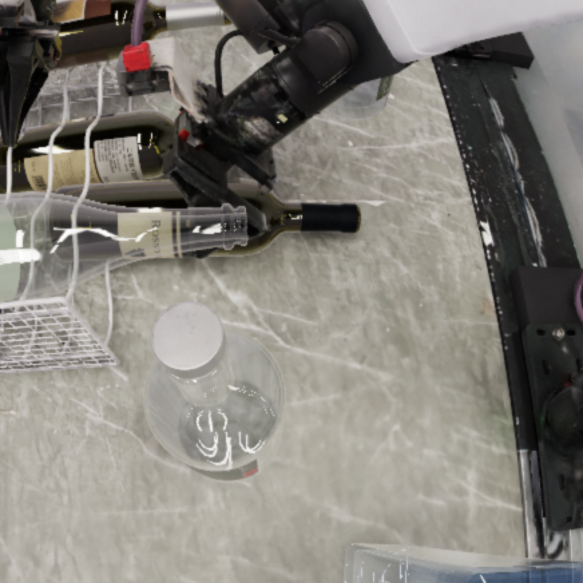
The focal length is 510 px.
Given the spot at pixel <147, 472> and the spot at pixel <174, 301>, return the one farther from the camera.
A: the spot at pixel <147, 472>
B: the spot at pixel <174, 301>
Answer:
B
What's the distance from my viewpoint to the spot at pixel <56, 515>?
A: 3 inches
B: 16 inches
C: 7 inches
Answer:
B
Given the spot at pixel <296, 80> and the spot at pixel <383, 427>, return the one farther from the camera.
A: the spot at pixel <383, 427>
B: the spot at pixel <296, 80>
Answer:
A
